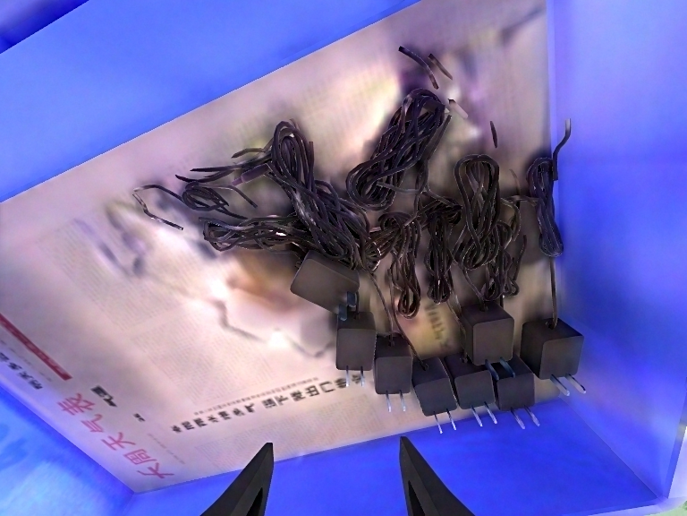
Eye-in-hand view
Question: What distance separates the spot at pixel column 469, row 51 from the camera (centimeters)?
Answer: approx. 14.3 centimeters

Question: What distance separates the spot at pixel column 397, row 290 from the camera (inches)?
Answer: approx. 8.1 inches

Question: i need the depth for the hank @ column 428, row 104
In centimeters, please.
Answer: approx. 15.0 centimeters

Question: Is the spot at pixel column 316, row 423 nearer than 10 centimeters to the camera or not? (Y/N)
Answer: N

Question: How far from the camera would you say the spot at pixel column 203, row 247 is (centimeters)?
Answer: approx. 19.2 centimeters

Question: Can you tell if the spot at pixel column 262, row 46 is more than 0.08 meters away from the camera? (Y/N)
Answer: Y

